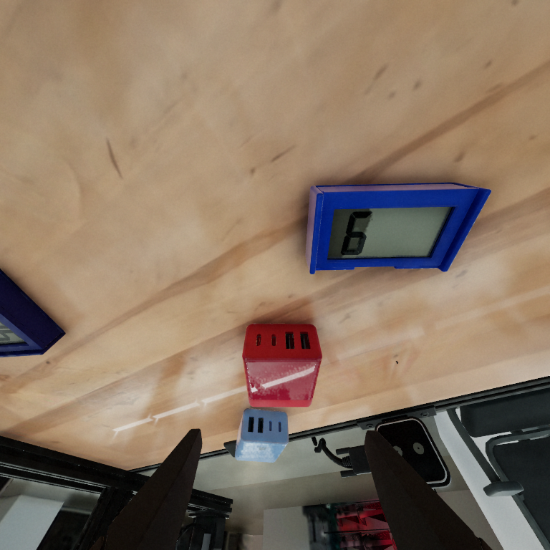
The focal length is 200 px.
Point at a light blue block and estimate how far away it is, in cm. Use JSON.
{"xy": [271, 439], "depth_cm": 17.9}
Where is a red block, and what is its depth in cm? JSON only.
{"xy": [278, 367], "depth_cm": 10.9}
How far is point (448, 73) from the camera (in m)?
0.06
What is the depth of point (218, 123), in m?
0.07
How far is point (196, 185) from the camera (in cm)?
8.3
